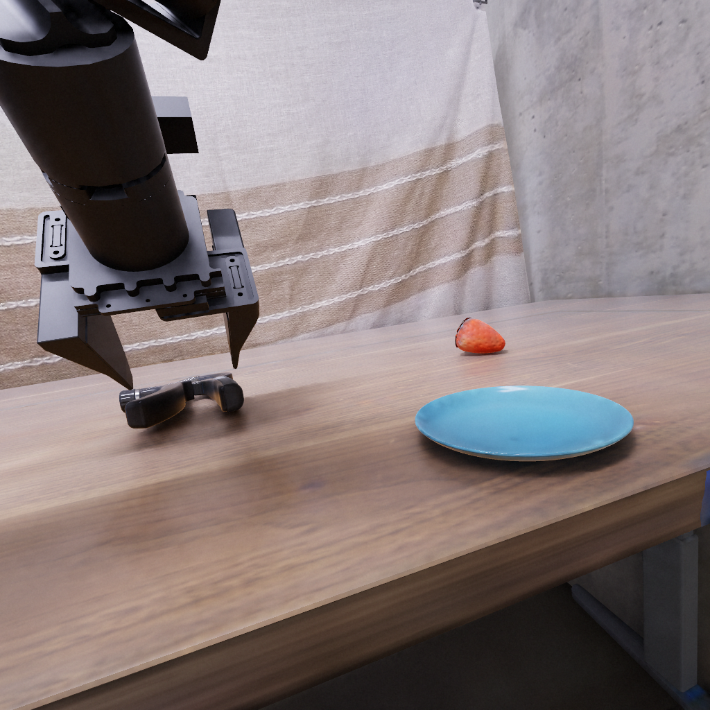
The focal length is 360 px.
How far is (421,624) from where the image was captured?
4.21 inches

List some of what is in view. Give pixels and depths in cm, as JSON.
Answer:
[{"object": "black hand grip exerciser", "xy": [153, 412], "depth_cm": 27.4}, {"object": "blue plate", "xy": [457, 426], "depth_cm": 19.7}]

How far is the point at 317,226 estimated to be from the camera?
0.818 meters

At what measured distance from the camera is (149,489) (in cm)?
17.9

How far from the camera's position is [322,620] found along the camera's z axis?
9.8 centimetres

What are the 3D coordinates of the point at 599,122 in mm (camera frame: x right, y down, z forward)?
(538, -512, 801)

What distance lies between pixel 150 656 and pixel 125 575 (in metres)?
0.039

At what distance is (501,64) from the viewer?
104.9 centimetres

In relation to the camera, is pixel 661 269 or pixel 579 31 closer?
pixel 661 269

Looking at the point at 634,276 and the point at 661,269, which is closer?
the point at 661,269

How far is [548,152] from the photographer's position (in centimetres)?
94.1

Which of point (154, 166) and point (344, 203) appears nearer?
point (154, 166)

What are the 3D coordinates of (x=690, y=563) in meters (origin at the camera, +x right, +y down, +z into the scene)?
(0.672, 0.417, 0.730)

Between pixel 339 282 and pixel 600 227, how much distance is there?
0.613 meters

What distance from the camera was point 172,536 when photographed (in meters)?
0.136

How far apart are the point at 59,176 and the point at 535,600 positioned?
1.392m

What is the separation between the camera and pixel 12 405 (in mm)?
480

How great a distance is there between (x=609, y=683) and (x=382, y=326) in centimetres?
97.9
